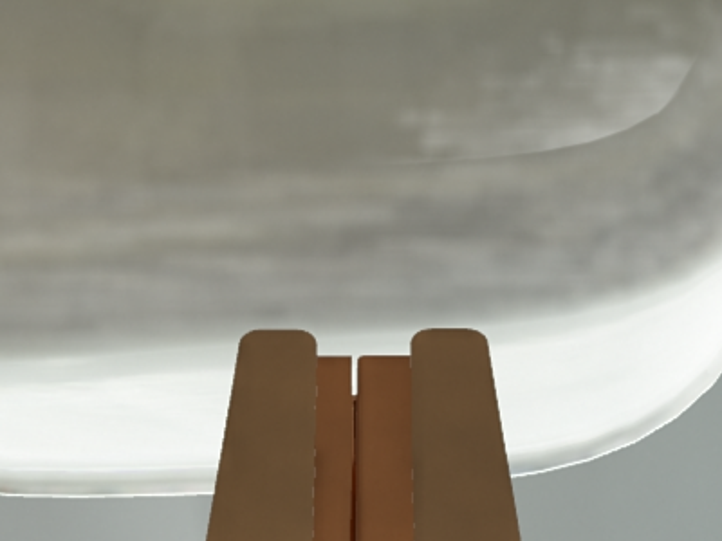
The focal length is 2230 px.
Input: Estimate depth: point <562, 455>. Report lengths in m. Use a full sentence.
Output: The distance from the camera to point <562, 455> is 0.254 m.
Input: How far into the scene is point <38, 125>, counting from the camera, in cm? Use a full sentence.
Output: The distance between the lens and point <38, 125> is 17.8 cm.
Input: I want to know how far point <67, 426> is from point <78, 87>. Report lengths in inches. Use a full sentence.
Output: Going straight from point <67, 426> to point <78, 87> covers 1.9 in.
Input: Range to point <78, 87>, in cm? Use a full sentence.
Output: In this image, the depth of point <78, 87> is roughly 17.9 cm.
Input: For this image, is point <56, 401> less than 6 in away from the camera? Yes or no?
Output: no
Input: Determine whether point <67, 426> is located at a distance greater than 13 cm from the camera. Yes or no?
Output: yes
